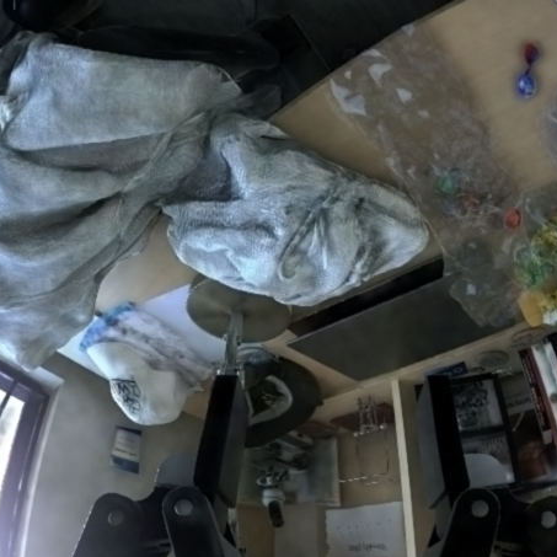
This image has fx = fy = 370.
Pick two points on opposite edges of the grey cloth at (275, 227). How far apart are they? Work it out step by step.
Physical span ≈ 19.0 cm
Edge pixels: (224, 283), (335, 164)
Span in the image = √((335 - 224)² + (283 - 164)²) = 163 px
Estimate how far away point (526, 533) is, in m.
0.069
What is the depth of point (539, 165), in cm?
39.6
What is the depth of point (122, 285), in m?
0.557
